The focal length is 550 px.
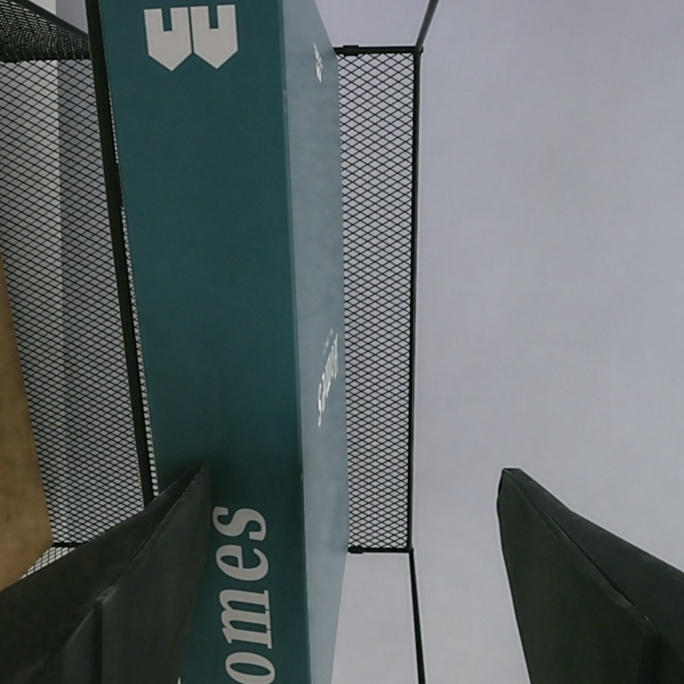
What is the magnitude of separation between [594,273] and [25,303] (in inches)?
15.85

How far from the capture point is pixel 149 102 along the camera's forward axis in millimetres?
125

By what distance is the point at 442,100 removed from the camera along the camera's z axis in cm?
42.6

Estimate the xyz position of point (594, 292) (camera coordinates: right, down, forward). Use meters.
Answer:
(0.192, -0.038, 0.420)

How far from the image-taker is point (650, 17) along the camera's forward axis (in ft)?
1.352

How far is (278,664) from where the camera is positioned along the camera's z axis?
0.162m

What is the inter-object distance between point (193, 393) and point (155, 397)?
0.033 ft

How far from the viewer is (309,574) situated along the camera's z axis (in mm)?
162

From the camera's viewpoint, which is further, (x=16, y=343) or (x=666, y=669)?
(x=16, y=343)

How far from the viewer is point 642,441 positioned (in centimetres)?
42.0

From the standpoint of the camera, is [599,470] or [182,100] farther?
[599,470]

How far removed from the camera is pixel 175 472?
0.486 feet

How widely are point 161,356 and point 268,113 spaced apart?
6.4 cm

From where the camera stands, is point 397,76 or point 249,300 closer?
point 249,300

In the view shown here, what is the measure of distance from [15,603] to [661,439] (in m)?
0.446

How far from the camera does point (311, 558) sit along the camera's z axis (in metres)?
0.168

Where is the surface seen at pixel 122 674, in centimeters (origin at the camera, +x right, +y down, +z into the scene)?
(-3.7, 5.6, 9.3)

